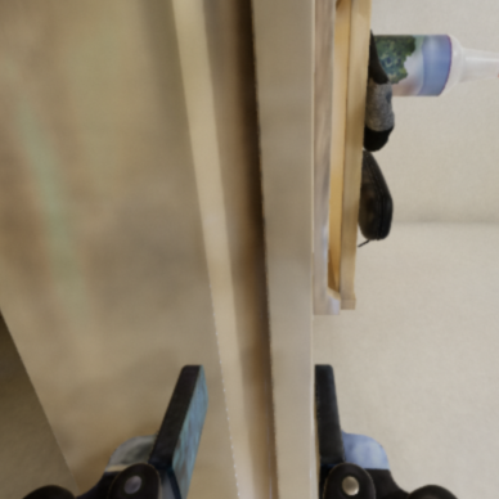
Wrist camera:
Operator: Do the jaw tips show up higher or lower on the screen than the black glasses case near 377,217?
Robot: In the frame, the jaw tips appear lower than the black glasses case near 377,217.
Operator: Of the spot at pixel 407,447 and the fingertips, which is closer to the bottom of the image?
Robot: The spot at pixel 407,447 is closer to the bottom edge than the fingertips.
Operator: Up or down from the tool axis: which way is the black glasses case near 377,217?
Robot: Move down.
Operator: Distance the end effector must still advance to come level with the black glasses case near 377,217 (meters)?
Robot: That'd be 0.268 m.
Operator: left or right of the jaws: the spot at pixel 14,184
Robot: Left, as far as I can tell.
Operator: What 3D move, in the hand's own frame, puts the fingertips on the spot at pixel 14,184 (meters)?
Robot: In the end effector's own frame, reaching the spot at pixel 14,184 takes a move of 0.090 m to the left, 0.070 m up and 0.025 m forward.
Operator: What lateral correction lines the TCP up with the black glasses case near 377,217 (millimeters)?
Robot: From here, 105 mm to the right.
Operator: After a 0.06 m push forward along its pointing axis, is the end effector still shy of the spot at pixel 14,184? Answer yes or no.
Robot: No
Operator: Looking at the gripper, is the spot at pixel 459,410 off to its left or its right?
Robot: Right, no doubt.
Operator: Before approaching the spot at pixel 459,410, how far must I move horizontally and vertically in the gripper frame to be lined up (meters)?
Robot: Move the gripper 0.224 m to the right and 0.282 m down.
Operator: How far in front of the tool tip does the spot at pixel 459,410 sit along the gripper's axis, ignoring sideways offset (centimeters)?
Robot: 21.9 cm forward.
